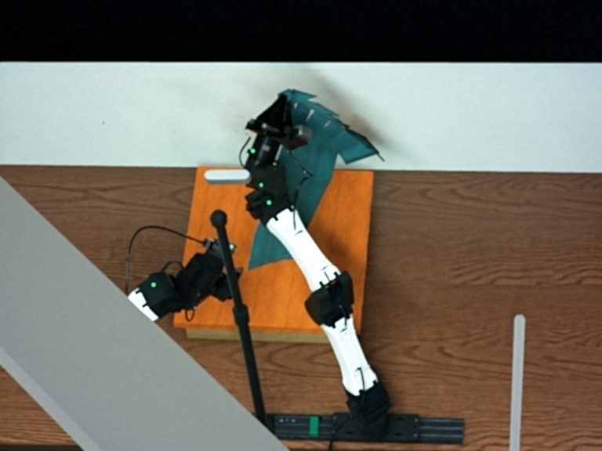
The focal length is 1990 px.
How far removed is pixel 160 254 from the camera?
4.868 meters

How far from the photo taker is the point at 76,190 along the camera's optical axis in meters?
5.006

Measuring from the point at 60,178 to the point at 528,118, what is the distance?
1.191m

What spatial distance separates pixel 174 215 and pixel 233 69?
435 mm

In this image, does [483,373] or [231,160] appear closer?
[483,373]

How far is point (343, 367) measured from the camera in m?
4.372

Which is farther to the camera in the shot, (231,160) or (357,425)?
(231,160)

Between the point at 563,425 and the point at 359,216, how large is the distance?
715mm

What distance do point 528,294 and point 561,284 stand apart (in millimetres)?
83

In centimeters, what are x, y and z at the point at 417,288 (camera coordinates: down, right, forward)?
(15.1, 27.9, 475.8)

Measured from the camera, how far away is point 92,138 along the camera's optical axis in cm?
496.9

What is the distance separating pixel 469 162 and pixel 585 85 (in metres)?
0.396

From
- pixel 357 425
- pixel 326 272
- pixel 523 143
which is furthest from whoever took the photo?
pixel 523 143

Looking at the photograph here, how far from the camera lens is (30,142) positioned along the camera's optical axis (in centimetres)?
499.6

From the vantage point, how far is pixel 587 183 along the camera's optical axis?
193.47 inches

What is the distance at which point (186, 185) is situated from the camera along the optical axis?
16.379 ft

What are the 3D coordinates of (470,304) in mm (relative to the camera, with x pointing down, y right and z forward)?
(187, 403, 4721)

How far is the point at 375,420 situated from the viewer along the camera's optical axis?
4438 mm

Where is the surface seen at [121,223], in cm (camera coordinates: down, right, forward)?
(-0.5, -44.5, 493.4)

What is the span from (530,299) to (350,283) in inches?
25.73

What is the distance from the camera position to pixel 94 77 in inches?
188.48

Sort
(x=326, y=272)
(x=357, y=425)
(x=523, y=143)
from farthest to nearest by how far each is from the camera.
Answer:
(x=523, y=143)
(x=357, y=425)
(x=326, y=272)
